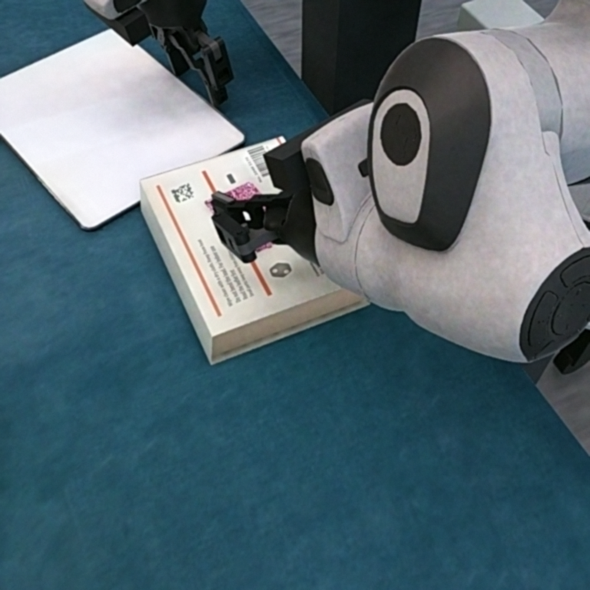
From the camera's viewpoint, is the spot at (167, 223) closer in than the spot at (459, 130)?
No

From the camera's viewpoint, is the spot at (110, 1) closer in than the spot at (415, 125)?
No

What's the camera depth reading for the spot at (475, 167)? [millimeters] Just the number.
350

